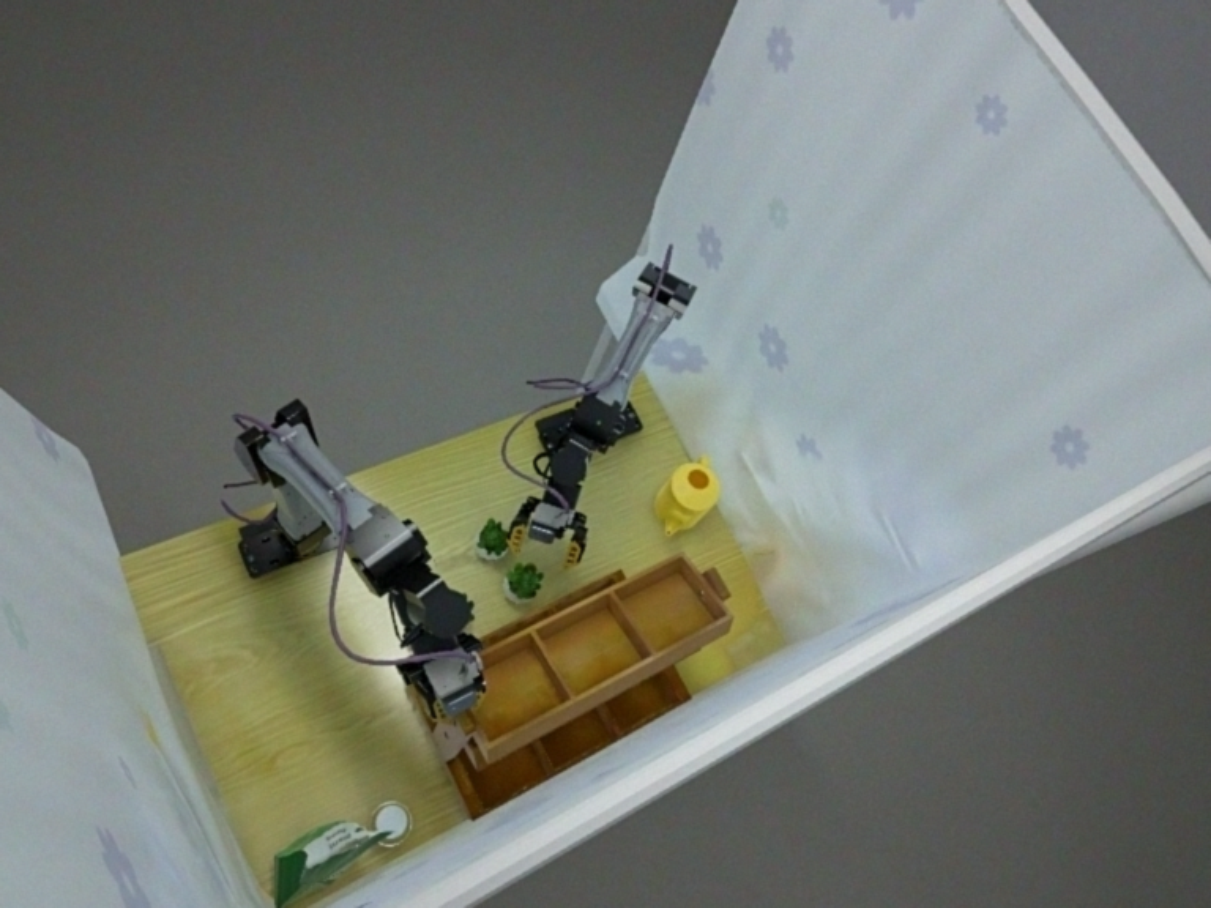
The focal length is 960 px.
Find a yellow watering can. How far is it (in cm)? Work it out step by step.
Location: (674, 498)
Opposite edges: (674, 469), (700, 520)
Span in the image = √((700 − 674)² + (520 − 469)²) = 57 px
Actual span ≈ 11.0 cm
Depth = focal length × actual span / span in the image = 960 × 11.0 / 57 = 185.3 cm
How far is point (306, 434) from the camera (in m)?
1.217
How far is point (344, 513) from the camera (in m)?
1.149
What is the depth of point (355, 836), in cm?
134.2
